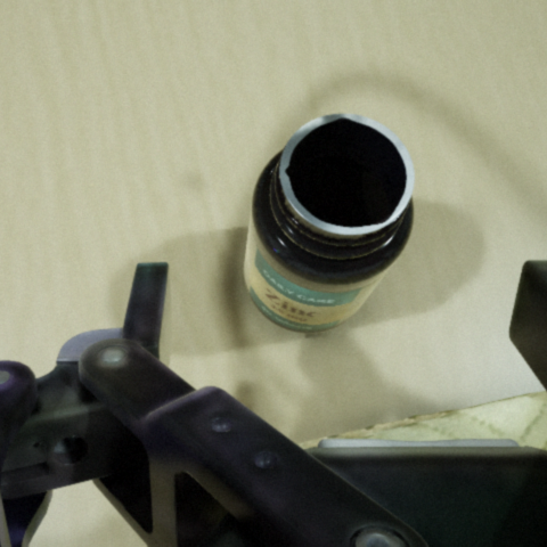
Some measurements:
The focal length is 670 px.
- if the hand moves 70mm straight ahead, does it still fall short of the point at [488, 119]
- Yes
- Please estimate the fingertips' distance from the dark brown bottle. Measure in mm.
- The straight-line distance between the gripper tips and the dark brown bottle is 15mm.
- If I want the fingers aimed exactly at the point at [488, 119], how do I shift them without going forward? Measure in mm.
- To face the point at [488, 119] head-on, the hand should translate 84mm to the right and 11mm up.
